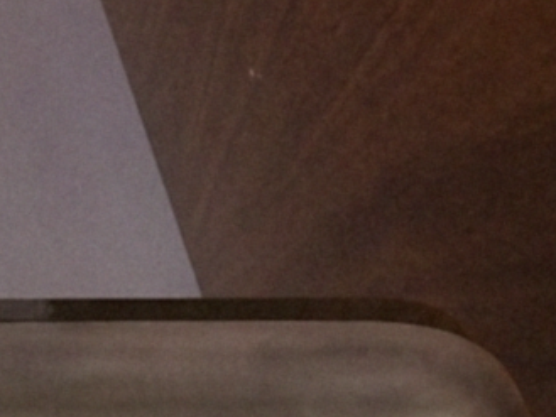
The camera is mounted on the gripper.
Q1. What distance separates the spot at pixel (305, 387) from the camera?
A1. 7.1 centimeters

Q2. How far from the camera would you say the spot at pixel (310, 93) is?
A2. 37.1 centimeters

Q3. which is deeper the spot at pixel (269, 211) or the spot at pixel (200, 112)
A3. the spot at pixel (200, 112)

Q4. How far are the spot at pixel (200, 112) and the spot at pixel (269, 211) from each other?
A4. 9.0 centimeters

